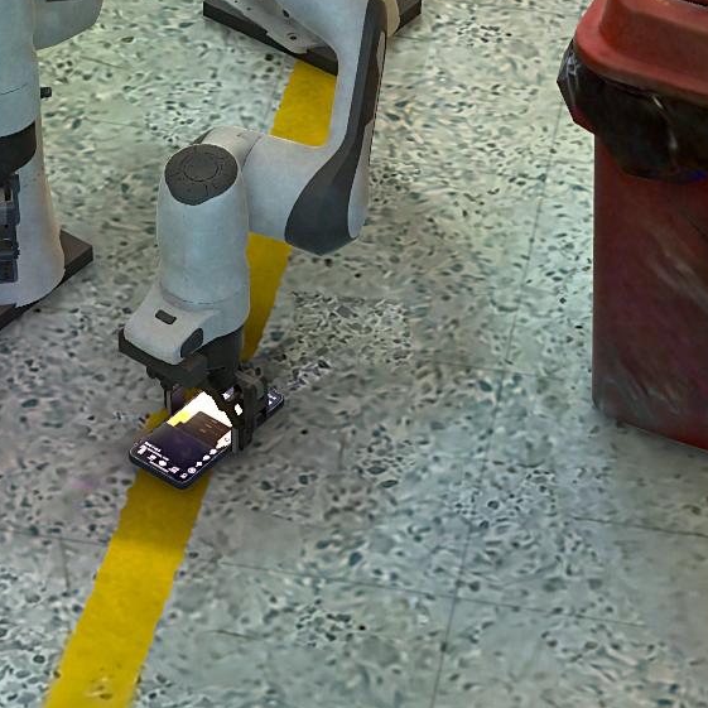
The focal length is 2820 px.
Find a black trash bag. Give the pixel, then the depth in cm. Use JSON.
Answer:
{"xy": [697, 144], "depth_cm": 257.5}

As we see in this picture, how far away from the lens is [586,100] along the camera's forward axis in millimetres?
2625

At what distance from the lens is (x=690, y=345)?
9.095 feet

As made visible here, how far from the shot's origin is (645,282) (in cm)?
274.7

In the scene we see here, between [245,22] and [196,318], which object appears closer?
[196,318]

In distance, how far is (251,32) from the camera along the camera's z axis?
11.084 feet

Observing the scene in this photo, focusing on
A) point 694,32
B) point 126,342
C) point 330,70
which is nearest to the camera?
point 694,32

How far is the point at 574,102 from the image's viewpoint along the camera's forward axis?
103.92 inches

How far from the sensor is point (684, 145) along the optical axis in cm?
258.0

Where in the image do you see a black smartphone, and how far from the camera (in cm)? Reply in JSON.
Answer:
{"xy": [194, 443], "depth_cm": 283.1}

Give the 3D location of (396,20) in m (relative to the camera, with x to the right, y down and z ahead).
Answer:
(0.051, -0.399, 3.380)

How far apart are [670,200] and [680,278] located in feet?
0.306

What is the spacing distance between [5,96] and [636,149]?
591mm

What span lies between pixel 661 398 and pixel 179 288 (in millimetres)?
511

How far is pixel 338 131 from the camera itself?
8.850 ft

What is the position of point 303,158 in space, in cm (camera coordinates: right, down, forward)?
(-4.8, -18.7, 269.0)

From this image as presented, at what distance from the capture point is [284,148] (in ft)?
8.862

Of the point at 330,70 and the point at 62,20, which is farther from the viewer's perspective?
the point at 330,70

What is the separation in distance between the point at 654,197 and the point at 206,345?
1.488ft
